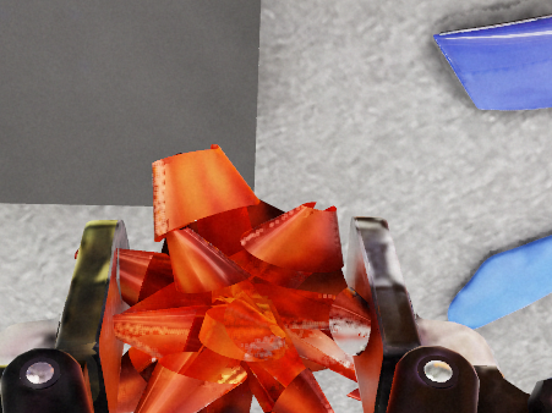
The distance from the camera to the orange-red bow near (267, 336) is 13.4 centimetres.
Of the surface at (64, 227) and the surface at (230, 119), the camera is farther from the surface at (64, 227).
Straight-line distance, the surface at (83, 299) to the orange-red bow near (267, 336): 3.2 centimetres.
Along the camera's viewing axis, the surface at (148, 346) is 15.1 centimetres out.
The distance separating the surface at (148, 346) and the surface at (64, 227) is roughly 18.3 centimetres.
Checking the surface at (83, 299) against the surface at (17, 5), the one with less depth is the surface at (83, 299).
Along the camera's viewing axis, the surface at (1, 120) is 23.5 centimetres out.
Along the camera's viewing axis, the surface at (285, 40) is 28.6 centimetres out.
